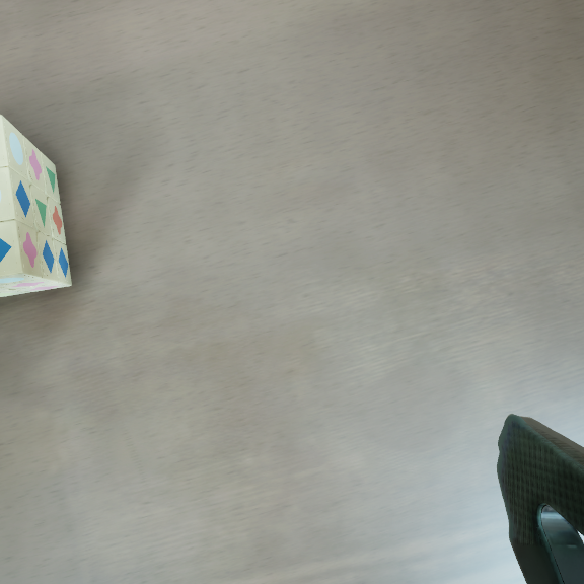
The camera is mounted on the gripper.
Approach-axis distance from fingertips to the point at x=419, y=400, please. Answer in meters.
Around 0.108 meters

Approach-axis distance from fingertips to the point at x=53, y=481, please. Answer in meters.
Around 0.087 meters

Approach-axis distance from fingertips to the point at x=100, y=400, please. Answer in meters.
Around 0.105 meters

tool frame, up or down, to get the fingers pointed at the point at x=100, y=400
Down

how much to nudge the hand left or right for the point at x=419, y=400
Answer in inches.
3.2 inches to the right

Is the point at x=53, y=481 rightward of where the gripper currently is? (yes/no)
No

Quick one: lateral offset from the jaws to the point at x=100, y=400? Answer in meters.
0.059 meters to the left

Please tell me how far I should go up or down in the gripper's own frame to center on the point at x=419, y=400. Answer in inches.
2.9 inches down

